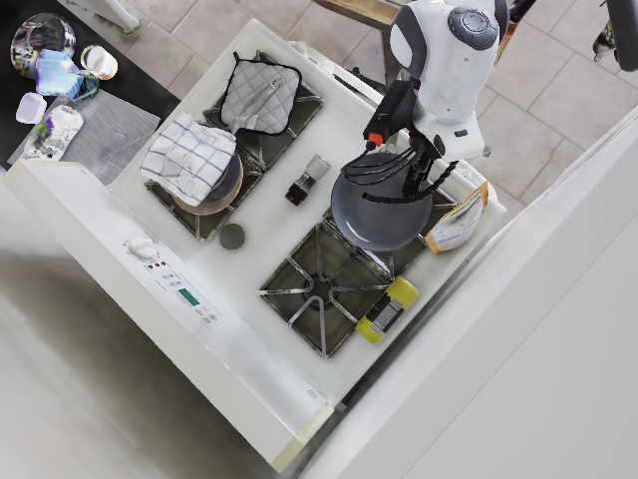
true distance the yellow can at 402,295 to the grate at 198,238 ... 476 millimetres
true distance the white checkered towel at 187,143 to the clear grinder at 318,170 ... 279 millimetres
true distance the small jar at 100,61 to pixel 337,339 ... 1111 millimetres
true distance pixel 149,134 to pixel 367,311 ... 826 millimetres
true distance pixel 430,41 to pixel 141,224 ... 671 millimetres
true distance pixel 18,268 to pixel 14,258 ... 40 millimetres
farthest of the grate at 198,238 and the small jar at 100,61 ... the small jar
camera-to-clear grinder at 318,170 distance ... 1057 millimetres
